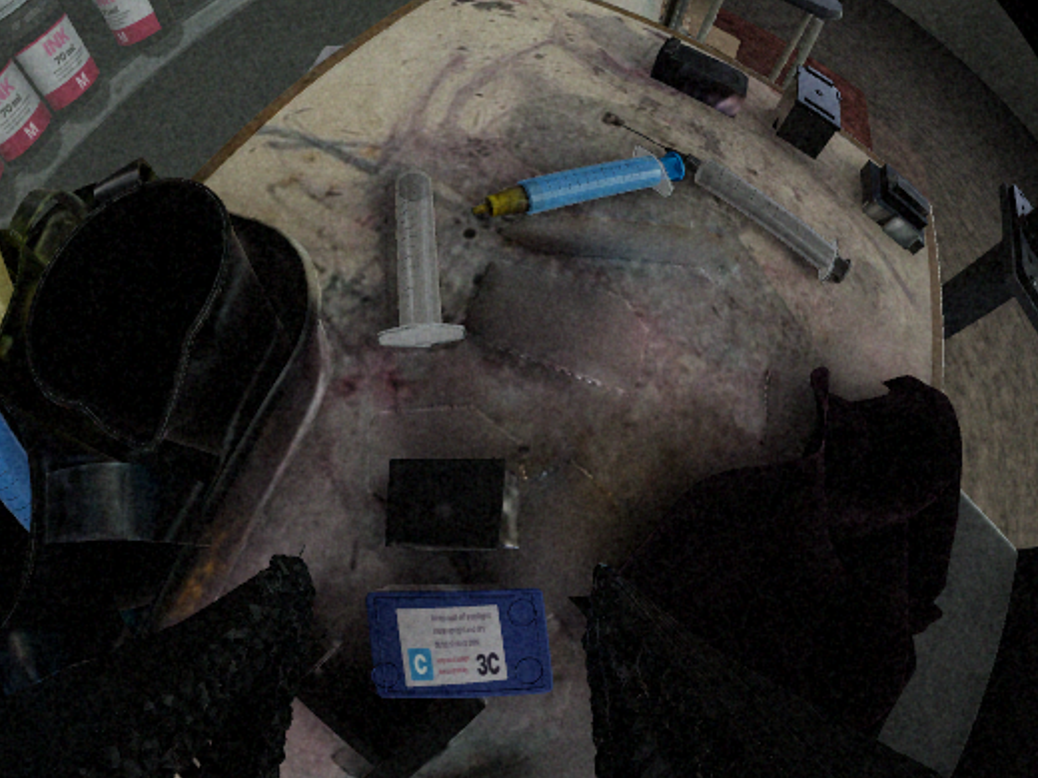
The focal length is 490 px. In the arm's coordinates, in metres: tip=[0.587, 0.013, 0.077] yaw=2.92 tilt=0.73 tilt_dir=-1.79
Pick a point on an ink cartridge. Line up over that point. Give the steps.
Ink cartridge: at (478, 619)
Where the gripper would land: (451, 577)
Gap right in the picture: about 0.007 m
Gap up in the picture: about -0.009 m
Picture right, in the arm's axes = (cos(yaw), sin(yaw)) = (cos(2.92), sin(2.92)) = (-0.976, 0.220)
Picture up, in the arm's axes = (-sin(yaw), cos(yaw)) = (-0.220, -0.976)
Move = gap right * picture right + gap up * picture up = 0.007 * (-0.976, 0.220) + (-0.009) * (-0.220, -0.976) = (-0.005, 0.010) m
Target = tip + move = (0.587, 0.013) + (-0.005, 0.010) = (0.582, 0.023) m
Distance to move = sqrt((-0.005)^2 + 0.010^2) = 0.011 m
Already lined up (within 0.02 m)? 0.011 < 0.02, so yes
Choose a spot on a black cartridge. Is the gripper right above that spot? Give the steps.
Black cartridge: at (484, 491)
Where the gripper would land: (451, 577)
Gap right in the picture: about 0.008 m
Gap up in the picture: about 0.024 m
Picture right, in the arm's axes = (cos(yaw), sin(yaw)) = (cos(2.92), sin(2.92)) = (-0.976, 0.220)
Picture up, in the arm's axes = (-sin(yaw), cos(yaw)) = (-0.220, -0.976)
Move = gap right * picture right + gap up * picture up = 0.008 * (-0.976, 0.220) + 0.024 * (-0.220, -0.976) = (-0.013, -0.022) m
Target = tip + move = (0.587, 0.013) + (-0.013, -0.022) = (0.574, -0.009) m
Distance to move = sqrt((-0.013)^2 + (-0.022)^2) = 0.026 m
Lined up (within 0.02 m)? 0.026 >= 0.02, so no
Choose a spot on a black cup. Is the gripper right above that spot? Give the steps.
Black cup: at (178, 278)
Where the gripper would land: (451, 577)
Gap right in the picture: about -0.093 m
Gap up in the picture: about 0.086 m
Picture right, in the arm's axes = (cos(yaw), sin(yaw)) = (cos(2.92), sin(2.92)) = (-0.976, 0.220)
Picture up, in the arm's axes = (-sin(yaw), cos(yaw)) = (-0.220, -0.976)
Move = gap right * picture right + gap up * picture up = -0.093 * (-0.976, 0.220) + 0.086 * (-0.220, -0.976) = (0.072, -0.104) m
Target = tip + move = (0.587, 0.013) + (0.072, -0.104) = (0.659, -0.091) m
Distance to move = sqrt(0.072^2 + (-0.104)^2) = 0.126 m
Lined up (within 0.02 m)? 0.126 >= 0.02, so no
